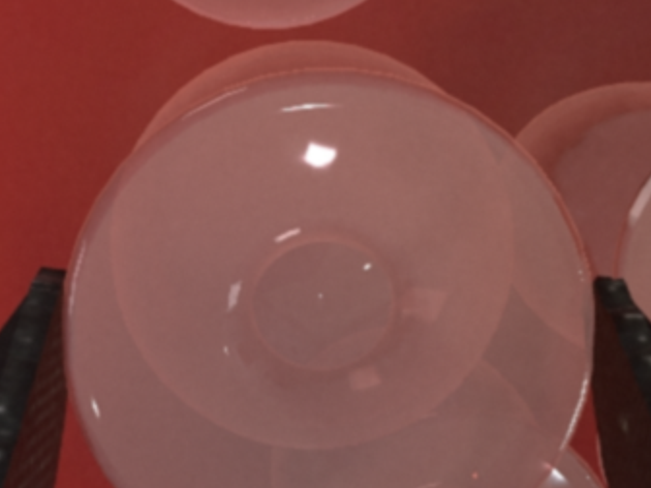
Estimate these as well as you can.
From this vantage point, how far off is the clear glass near [299, 359], in inches? Round it.
5
Depth reading at the spot at pixel [49, 411], in inches? Round it.
4
How far into the scene is the spot at pixel [429, 45], counting from the camera, in inches? Round it.
11
Given the spot at pixel [2, 403] and the spot at pixel [8, 301], return the one farther from the camera.
spot at pixel [8, 301]
Depth of the spot at pixel [31, 264] from the viewer, in inches? Round it.
11
Taking 2 in as the threshold, is the spot at pixel [47, 283] beyond it from the camera?
yes
distance from camera to the spot at pixel [601, 335], in inches? Round it.
5
